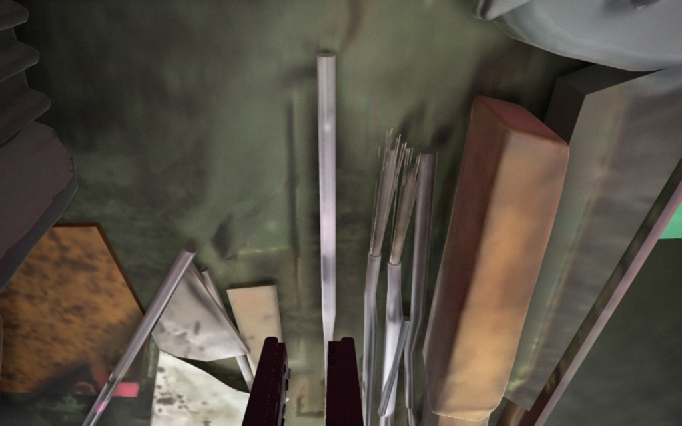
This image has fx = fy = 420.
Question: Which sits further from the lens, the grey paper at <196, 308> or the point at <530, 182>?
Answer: the grey paper at <196, 308>

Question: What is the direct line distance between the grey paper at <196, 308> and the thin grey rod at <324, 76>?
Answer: 9.7 centimeters

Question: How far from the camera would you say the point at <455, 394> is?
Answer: 14.2 centimeters

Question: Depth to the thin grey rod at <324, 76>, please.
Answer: 10.8 centimeters

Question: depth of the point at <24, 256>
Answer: 7.5 centimeters

